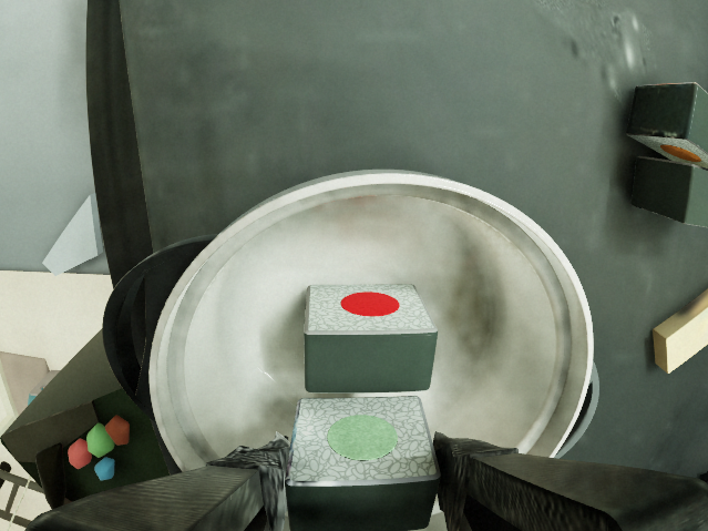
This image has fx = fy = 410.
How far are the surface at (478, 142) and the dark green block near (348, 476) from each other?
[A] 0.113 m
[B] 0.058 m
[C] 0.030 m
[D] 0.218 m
A
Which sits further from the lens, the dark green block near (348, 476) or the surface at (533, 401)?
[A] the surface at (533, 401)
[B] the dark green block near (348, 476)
A
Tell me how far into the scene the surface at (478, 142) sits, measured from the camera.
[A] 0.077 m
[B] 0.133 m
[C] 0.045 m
B
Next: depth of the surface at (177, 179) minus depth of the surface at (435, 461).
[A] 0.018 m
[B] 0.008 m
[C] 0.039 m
C
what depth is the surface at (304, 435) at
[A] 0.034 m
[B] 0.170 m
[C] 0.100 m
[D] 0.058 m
C
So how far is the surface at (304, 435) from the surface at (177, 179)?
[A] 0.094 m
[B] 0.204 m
A
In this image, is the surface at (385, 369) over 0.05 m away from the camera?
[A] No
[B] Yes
B
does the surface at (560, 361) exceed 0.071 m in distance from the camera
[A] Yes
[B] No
A
